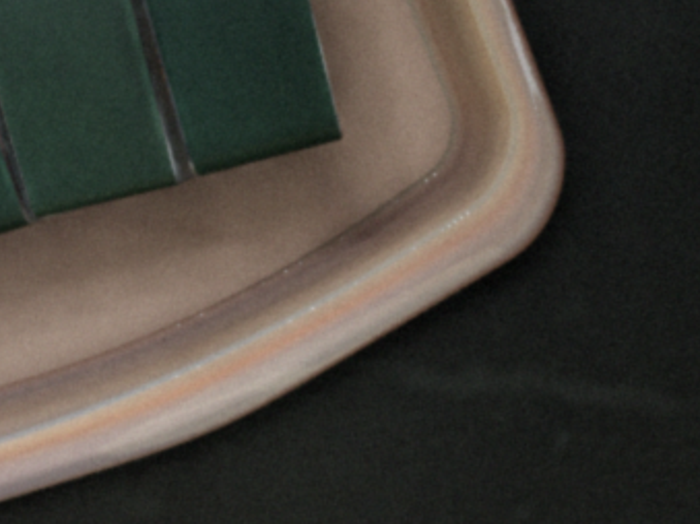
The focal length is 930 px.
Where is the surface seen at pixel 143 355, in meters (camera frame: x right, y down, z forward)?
(-0.038, 0.017, 0.167)

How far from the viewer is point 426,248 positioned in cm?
15.8

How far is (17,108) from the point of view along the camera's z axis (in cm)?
12.6

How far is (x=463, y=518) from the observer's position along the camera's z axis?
17.9 cm

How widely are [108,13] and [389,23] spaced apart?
0.056 m

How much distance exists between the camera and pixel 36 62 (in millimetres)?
125

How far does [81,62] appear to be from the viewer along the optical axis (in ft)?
0.411

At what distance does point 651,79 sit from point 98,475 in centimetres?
12.6

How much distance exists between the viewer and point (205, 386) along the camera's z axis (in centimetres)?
16.0

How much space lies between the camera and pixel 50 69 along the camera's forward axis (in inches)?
4.93

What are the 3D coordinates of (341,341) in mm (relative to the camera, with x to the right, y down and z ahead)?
(-2, 14, 161)

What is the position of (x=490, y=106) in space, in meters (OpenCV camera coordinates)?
(0.023, -0.026, 0.160)

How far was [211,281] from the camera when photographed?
0.169 meters

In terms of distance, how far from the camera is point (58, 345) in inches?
6.69
